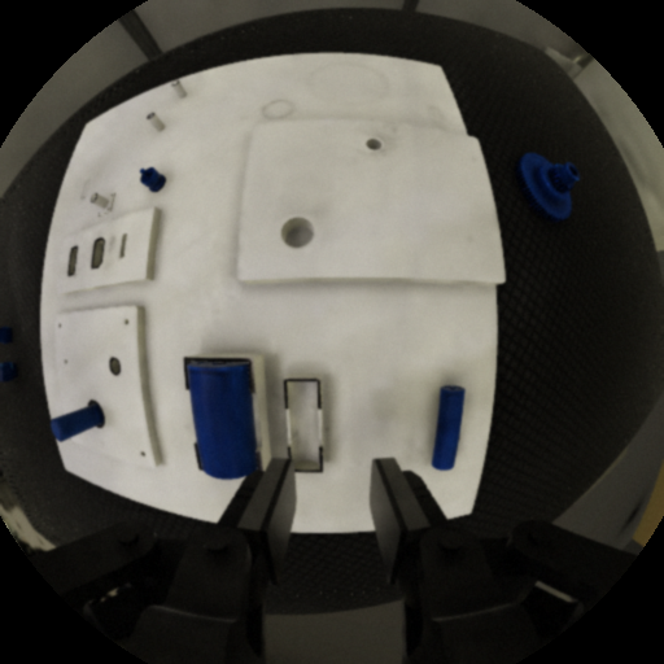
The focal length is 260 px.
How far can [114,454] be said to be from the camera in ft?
0.43

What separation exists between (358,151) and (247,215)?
0.07 metres

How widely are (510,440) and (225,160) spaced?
0.28 meters

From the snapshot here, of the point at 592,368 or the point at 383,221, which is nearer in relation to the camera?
the point at 383,221

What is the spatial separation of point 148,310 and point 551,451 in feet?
1.08

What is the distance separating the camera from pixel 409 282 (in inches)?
5.48

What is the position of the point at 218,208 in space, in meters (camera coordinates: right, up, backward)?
(-0.070, 0.076, -0.138)

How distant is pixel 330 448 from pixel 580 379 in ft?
0.71

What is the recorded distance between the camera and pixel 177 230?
0.453 feet

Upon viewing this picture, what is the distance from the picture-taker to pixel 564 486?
0.15 m

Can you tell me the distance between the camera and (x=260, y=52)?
14.0 centimetres

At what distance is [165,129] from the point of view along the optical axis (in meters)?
0.14

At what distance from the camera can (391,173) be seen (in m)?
0.12

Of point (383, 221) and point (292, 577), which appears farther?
point (292, 577)

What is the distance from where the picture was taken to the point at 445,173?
0.13m

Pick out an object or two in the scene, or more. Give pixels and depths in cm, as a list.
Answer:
- thick blue cylinder [234,413]: 11.2 cm
- small blue gear [564,175]: 11.0 cm
- blue upright peg [84,416]: 11.5 cm
- thin blue cylinder [446,426]: 12.9 cm
- large blue gear [550,209]: 13.6 cm
- small blue flanged cylinder [156,180]: 12.7 cm

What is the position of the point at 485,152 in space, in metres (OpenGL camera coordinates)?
(0.120, 0.140, -0.145)
